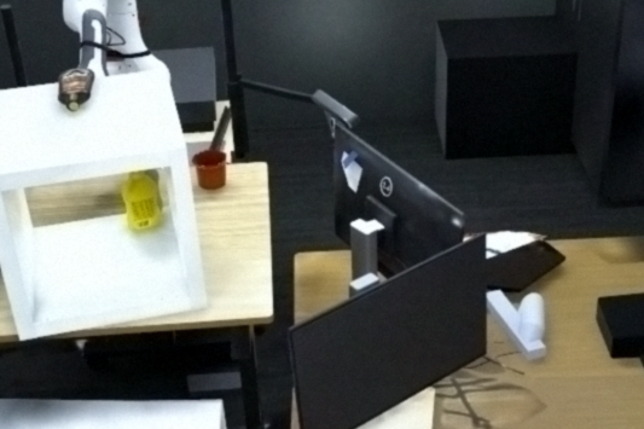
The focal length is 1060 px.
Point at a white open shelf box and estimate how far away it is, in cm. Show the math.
Pixel: (135, 134)
Edges: (72, 111), (110, 323)
Apparent size = √((110 - 72)² + (323 - 111)²) = 215 px
Real size ≈ 46.7 cm
Distance from the camera = focal length × real size / apparent size = 1060 × 46.7 / 215 = 230.2 cm
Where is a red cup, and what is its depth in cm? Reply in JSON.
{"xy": [215, 175], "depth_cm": 276.2}
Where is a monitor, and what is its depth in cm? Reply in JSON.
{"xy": [373, 343], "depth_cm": 224.8}
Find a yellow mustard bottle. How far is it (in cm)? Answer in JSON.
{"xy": [141, 197], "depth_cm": 251.2}
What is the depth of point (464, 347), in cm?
244.7
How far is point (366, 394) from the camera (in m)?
2.299
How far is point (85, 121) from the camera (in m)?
2.247
